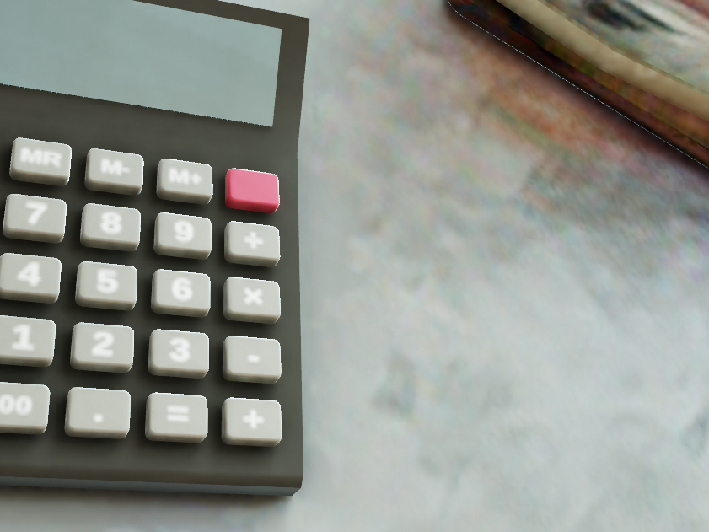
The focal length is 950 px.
If you stretched a string from pixel (199, 175) straight to the black calculator at (53, 256), how long would it be in cm? Roughly is fine. Answer: 5
Tell me which of the black calculator at (53, 256) and pixel (526, 468) is more distant from the lens. Answer: pixel (526, 468)
Estimate the camera's range to pixel (400, 99). Give it in cm. Roughly is fine. Answer: 35
Looking at this photo, what's the depth of pixel (140, 136) in cm? Roughly is fine. Answer: 28
